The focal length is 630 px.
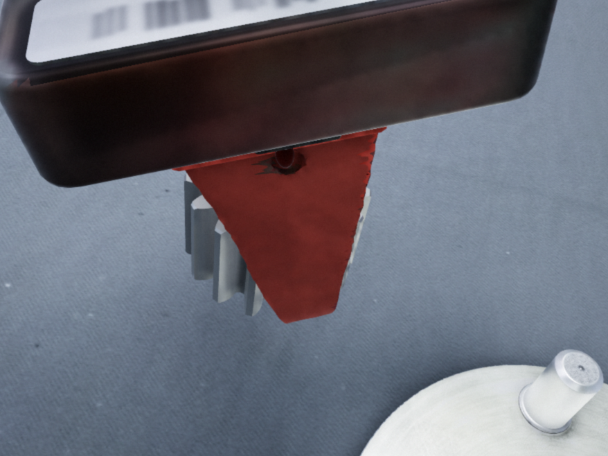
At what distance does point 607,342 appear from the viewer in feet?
0.757

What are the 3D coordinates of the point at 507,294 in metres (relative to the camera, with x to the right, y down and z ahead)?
(0.077, 0.025, 0.239)

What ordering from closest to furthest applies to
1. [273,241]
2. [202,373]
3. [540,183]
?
1. [273,241]
2. [202,373]
3. [540,183]

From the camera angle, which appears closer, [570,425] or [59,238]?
[570,425]

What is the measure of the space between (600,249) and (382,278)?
0.097m

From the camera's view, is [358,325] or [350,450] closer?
[350,450]

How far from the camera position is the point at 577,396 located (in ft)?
0.588

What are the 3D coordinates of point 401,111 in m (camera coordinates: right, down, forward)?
(0.009, -0.011, 0.060)

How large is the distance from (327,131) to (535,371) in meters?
0.176

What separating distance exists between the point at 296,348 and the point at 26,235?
0.106 metres

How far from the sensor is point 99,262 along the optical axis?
0.738 feet

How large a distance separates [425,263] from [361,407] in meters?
0.067

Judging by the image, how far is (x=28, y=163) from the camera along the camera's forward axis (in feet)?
0.825

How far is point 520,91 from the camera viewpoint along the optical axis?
0.061 m

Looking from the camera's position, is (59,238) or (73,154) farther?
(59,238)

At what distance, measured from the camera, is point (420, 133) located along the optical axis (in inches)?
11.63

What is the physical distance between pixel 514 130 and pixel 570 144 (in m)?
0.027

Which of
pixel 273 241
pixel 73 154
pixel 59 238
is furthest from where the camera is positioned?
pixel 59 238

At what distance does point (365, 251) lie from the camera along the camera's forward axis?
24.4 centimetres

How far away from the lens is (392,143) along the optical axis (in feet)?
0.945

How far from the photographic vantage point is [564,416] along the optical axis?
189mm

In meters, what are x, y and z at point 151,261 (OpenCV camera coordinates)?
(-0.055, 0.012, 0.228)

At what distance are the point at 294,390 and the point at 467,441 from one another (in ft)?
0.179
